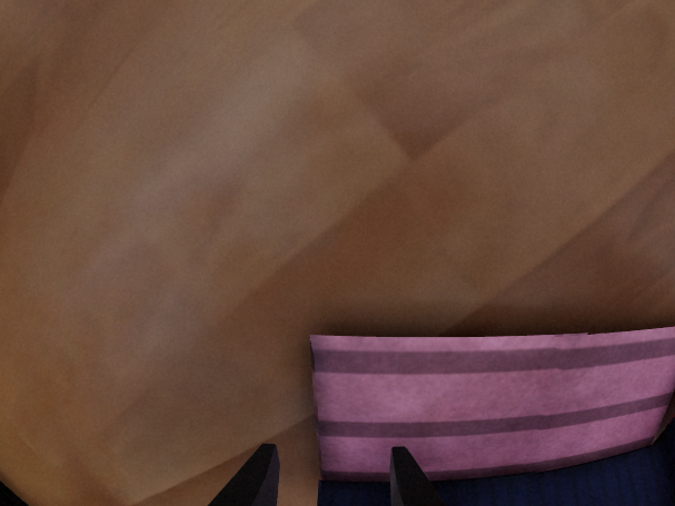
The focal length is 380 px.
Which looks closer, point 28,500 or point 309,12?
point 309,12

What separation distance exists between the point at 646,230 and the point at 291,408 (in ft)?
0.408

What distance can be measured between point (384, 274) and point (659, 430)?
15.8 cm

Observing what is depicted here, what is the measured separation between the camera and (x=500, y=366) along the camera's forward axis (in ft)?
0.304

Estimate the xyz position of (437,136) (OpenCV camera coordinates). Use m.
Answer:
(0.023, -0.027, 0.082)

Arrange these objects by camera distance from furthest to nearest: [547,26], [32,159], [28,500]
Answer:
[28,500] > [32,159] > [547,26]

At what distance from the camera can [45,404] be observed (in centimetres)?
13.3

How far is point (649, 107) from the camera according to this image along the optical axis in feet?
0.236

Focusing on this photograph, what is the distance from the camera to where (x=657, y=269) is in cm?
8.8

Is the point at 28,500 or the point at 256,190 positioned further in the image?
the point at 28,500

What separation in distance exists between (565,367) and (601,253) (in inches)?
1.36

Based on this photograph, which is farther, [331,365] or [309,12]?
[331,365]

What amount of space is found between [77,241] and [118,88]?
49mm

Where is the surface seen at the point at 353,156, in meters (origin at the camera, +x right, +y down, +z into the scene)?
(0.003, -0.022, 0.085)

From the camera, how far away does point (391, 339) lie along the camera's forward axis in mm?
94

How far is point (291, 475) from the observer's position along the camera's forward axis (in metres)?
0.130

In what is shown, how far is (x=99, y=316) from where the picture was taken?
109 millimetres

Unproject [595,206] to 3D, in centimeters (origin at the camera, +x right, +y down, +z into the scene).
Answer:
(6.9, -1.3, 8.4)

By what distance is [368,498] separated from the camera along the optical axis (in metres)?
0.107

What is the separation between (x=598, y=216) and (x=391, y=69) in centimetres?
6.7

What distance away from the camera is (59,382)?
0.125 m

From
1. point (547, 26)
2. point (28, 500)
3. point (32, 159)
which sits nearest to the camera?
point (547, 26)

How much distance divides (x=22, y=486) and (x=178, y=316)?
279mm
